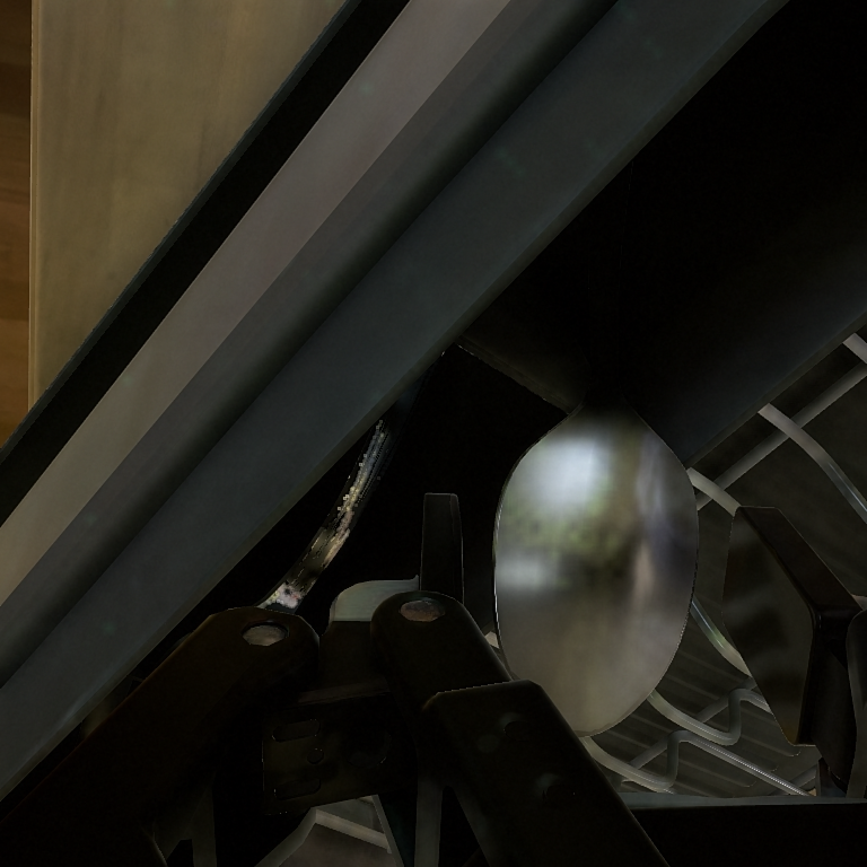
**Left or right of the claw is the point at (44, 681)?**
left

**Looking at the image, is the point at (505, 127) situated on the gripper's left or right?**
left

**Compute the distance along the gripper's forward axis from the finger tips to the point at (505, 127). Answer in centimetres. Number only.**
1.0

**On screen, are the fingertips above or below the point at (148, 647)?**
Above.

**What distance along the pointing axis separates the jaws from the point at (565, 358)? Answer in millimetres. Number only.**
23

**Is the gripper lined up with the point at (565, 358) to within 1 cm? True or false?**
False.

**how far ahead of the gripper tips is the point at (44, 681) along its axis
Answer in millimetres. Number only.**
22

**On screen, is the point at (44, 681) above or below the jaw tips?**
Below.

